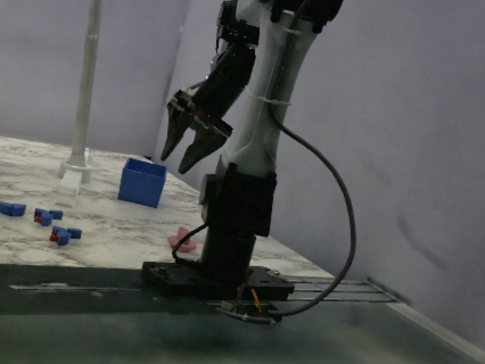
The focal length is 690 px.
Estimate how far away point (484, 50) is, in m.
0.946
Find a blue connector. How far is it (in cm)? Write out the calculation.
Location: (65, 236)
Edge pixels: (51, 235), (80, 238)
Size in the image = sqrt((80 - 51)^2 + (238 - 235)^2) = 29 px
Actual size: about 3.8 cm
Distance = focal length * actual size / size in the image = 690 * 3.8 / 29 = 90.4 cm
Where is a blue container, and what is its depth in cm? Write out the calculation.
Location: (136, 181)
Edge pixels: (120, 177), (162, 187)
Size in the image = sqrt((162 - 120)^2 + (187 - 177)^2) = 43 px
Actual size: about 7.4 cm
Distance = focal length * actual size / size in the image = 690 * 7.4 / 43 = 118.7 cm
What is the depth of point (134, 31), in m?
1.577
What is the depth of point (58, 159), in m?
1.376
